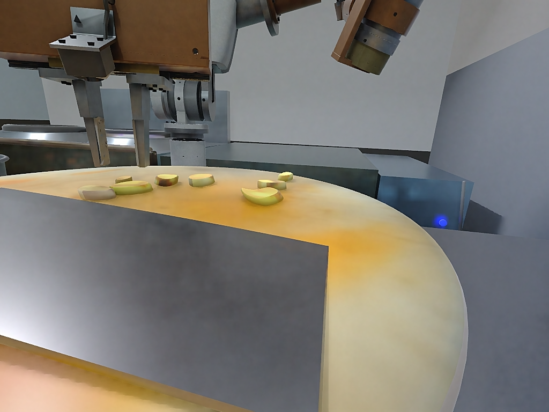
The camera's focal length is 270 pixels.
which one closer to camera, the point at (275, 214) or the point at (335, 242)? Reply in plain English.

The point at (335, 242) is closest.

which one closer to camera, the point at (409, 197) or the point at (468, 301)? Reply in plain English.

The point at (468, 301) is closest.

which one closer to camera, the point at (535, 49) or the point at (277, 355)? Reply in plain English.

The point at (277, 355) is closest.

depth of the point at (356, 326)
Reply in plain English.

About 8.0 cm from the camera.

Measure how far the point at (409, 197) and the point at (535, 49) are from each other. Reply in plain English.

That's roughly 69.1 cm.

